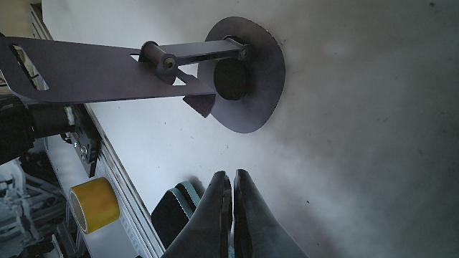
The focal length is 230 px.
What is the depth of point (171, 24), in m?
0.214
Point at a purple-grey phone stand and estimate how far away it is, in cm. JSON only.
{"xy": [250, 51], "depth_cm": 15.7}
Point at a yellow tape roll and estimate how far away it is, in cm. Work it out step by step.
Pixel: (90, 213)
Endpoints: (86, 182), (103, 226)
Span in pixels = √((103 − 86)² + (226 − 182)²) = 47 px
Actual span ≈ 8.8 cm
Distance from the camera = focal length × actual span / span in pixels = 230 × 8.8 / 47 = 43.1 cm
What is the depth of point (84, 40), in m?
0.369
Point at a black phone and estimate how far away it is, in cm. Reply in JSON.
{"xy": [191, 200], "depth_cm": 23.3}
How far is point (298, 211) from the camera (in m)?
0.166
